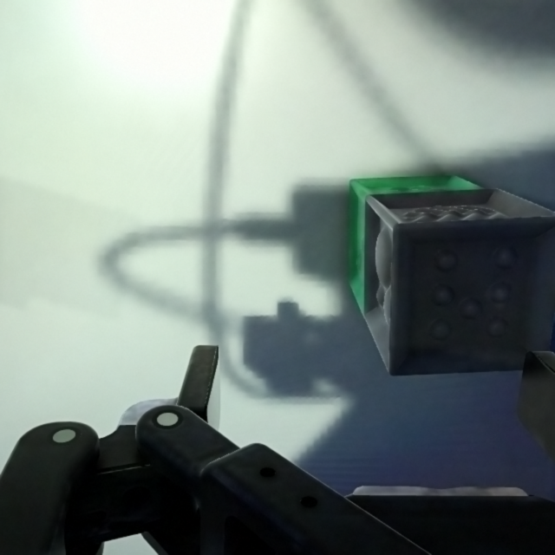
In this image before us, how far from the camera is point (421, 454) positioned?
0.329m

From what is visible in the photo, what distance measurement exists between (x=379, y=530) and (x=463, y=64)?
0.241 meters

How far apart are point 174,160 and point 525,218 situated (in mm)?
166

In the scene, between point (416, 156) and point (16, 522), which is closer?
point (16, 522)

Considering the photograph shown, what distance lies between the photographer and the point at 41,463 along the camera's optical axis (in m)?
0.095

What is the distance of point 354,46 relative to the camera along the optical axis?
26.0 cm

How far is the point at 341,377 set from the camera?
312mm

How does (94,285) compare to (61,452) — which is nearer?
(61,452)

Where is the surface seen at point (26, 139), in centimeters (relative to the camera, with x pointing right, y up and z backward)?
(-12.1, 6.7, -26.9)

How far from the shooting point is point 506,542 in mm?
84

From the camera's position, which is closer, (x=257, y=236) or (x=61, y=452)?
(x=61, y=452)

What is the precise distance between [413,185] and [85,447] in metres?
0.213

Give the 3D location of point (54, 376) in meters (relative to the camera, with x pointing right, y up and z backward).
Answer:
(-0.123, -0.055, -0.309)

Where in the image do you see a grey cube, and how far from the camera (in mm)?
(444, 289), 186 mm

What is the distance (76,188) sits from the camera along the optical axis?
0.909 ft

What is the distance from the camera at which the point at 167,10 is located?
25.3cm

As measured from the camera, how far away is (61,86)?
26.2 cm

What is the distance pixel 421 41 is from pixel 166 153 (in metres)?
0.131
